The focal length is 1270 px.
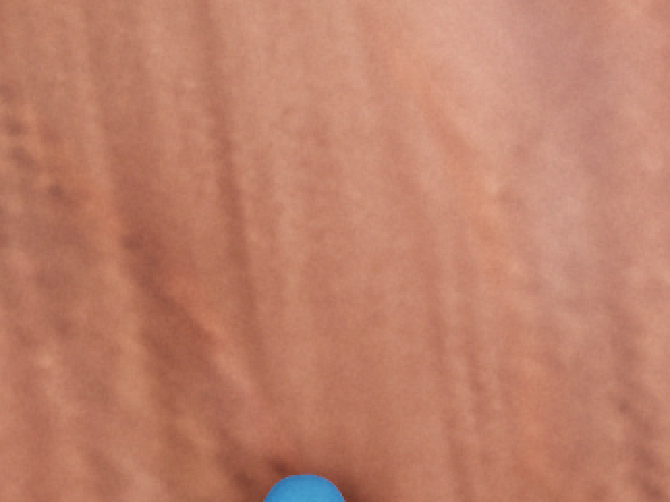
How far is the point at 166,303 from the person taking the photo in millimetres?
155

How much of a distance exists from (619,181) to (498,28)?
23mm

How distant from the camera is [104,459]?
0.157 meters

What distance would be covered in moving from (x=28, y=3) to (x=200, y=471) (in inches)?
2.36

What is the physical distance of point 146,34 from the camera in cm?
15.2

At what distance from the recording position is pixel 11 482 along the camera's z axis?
0.157m

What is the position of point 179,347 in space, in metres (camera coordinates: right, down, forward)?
(-0.019, 0.012, 0.155)

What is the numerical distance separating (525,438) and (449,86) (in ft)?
0.145

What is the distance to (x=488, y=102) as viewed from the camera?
152 millimetres

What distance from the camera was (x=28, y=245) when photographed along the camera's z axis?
0.154 metres

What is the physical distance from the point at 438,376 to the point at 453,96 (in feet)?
0.112

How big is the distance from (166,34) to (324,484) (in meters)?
0.056

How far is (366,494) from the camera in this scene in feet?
0.514

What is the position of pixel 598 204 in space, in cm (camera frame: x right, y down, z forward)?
(3.2, -0.6, 15.3)

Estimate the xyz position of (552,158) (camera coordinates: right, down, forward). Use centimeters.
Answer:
(2.6, -1.1, 15.2)

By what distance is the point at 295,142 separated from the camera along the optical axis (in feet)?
0.501

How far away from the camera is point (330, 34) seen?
15.1 cm
